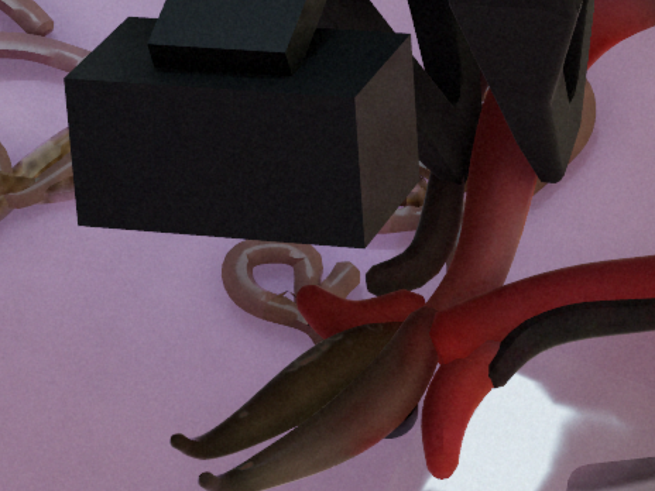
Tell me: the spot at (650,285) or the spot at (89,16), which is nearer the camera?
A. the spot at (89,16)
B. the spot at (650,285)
B
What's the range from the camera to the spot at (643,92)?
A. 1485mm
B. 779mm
B
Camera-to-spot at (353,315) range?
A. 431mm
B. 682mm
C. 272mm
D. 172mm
B
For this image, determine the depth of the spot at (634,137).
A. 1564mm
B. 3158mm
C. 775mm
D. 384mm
C
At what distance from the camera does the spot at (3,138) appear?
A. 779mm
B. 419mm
A
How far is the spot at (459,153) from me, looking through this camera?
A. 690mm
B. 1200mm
A
